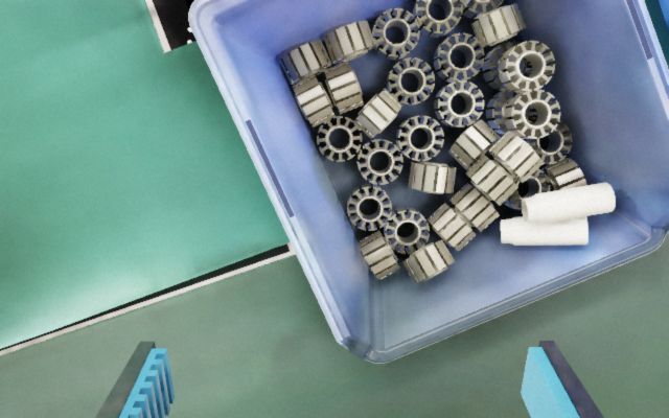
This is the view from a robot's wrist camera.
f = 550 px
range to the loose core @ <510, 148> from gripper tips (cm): 10.2
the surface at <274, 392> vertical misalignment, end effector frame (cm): down by 7.5
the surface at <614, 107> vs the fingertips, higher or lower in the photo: higher
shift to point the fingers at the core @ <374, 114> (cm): right by 1.2, up by 4.5
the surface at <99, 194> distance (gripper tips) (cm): 14.1
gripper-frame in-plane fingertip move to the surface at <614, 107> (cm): right by 8.9, up by 5.2
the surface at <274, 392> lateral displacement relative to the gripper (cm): left by 2.9
